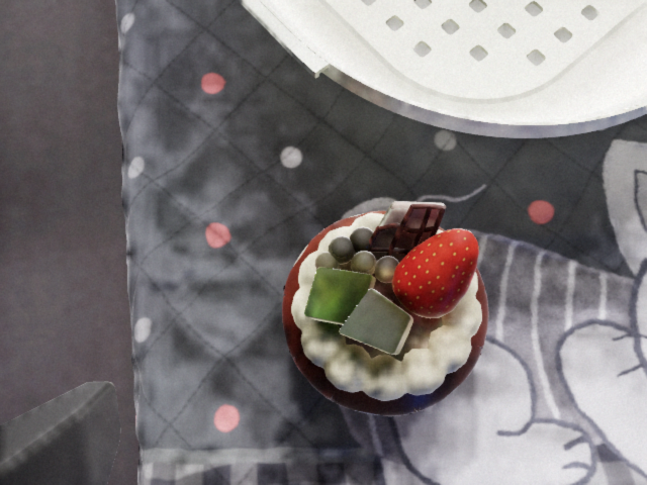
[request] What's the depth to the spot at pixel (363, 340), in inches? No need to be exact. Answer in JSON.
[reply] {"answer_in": 7}
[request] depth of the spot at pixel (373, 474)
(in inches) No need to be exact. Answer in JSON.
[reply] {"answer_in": 10}
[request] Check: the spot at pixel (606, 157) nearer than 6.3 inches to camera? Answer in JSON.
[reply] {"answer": false}
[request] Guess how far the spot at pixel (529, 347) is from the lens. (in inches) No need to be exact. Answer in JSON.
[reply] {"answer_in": 10}
